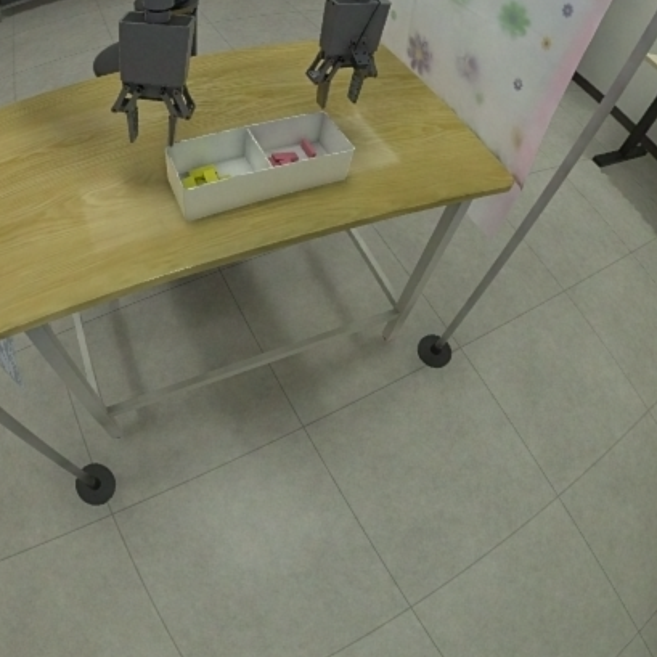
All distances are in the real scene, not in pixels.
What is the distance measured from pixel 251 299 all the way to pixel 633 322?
5.192ft

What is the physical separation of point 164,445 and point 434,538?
2.640 ft

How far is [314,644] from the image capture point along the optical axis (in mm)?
1066

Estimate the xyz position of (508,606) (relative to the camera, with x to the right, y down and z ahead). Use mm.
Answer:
(518, 811, 1172)

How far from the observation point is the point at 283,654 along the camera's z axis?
104.2 cm

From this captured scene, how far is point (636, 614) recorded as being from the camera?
1177mm

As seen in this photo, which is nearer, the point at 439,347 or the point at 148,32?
the point at 148,32

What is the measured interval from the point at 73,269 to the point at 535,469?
4.577 feet

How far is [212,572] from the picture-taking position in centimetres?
112.4

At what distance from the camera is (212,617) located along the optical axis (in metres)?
1.064

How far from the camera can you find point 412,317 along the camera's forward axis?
1609mm

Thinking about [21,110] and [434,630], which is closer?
[21,110]

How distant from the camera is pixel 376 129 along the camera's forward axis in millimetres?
925

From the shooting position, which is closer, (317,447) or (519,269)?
(317,447)

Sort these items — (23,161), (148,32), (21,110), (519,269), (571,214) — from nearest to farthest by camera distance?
(148,32)
(23,161)
(21,110)
(519,269)
(571,214)

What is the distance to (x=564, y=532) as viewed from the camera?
1.304m

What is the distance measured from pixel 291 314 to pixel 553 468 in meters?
0.998

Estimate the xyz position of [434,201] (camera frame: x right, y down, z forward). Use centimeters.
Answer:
(19.2, -23.2, 84.3)

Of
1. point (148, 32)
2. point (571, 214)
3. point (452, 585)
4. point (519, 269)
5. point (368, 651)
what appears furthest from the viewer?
point (571, 214)

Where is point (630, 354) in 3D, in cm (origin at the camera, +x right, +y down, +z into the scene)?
(123.1, 10.5, 169.7)

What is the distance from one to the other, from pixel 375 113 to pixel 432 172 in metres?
0.201

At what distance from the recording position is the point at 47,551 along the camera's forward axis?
3.477 feet

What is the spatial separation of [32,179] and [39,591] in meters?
1.041
